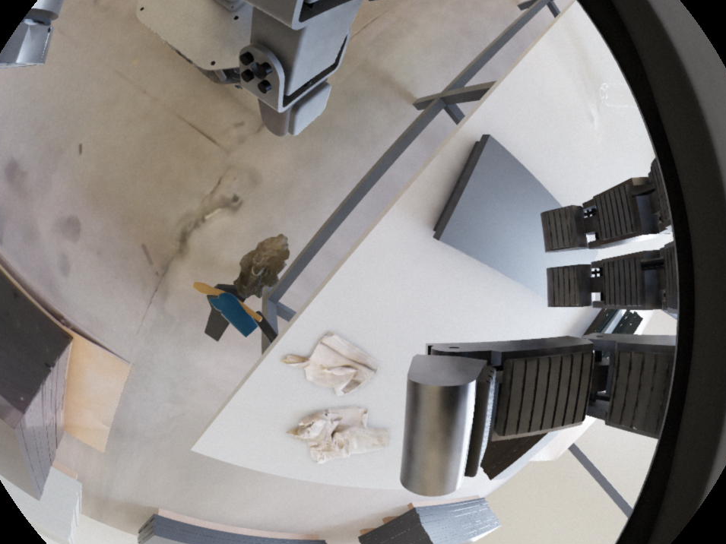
[INFO] 3D dist the small folded beige cloth seen at x=343, y=365 to the tan rectangular board seen at x=95, y=387: 169 centimetres
[INFO] 3D dist the spot at pixel x=534, y=10 to the large crumpled beige cloth seen at x=340, y=434: 188 centimetres
[INFO] 3D dist the spot at pixel x=285, y=115 to the spot at pixel x=324, y=229: 92 centimetres
[INFO] 3D dist the spot at pixel x=500, y=204 to the spot at pixel x=429, y=101: 82 centimetres
[INFO] 3D dist the spot at pixel x=451, y=194 to the spot at pixel x=305, y=428: 54 centimetres
[INFO] the large crumpled beige cloth seen at x=340, y=434 range from camera: 57 centimetres
[INFO] closer one (the small folded beige cloth seen at x=343, y=365, the spot at pixel x=285, y=115): The spot at pixel x=285, y=115
